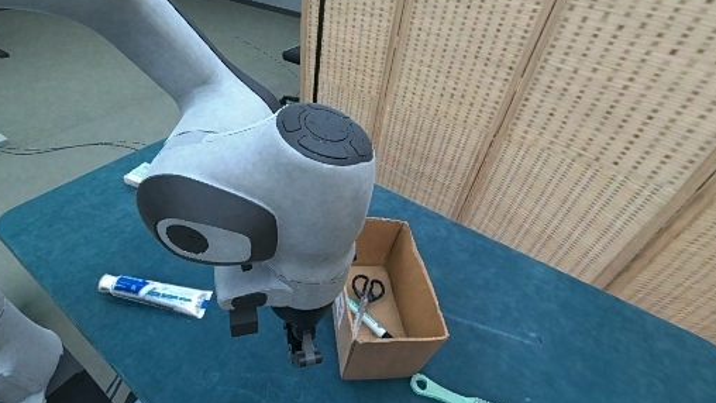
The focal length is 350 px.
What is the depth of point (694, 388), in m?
0.595
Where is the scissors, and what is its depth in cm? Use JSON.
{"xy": [361, 307], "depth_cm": 64.3}
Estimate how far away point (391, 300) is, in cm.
68.1
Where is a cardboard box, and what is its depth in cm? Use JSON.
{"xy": [398, 275], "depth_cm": 67.6}
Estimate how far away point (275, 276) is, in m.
0.307
